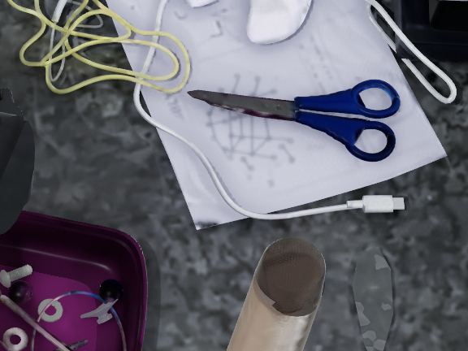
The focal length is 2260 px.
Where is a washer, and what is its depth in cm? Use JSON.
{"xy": [18, 331], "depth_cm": 128.2}
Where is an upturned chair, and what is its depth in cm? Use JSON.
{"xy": [285, 279], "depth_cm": 75.2}
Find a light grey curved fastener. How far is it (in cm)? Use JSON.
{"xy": [101, 314], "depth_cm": 128.4}
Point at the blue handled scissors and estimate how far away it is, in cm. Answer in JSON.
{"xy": [280, 110], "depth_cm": 135.9}
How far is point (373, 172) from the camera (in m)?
1.352
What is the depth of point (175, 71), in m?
1.362
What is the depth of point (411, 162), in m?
1.357
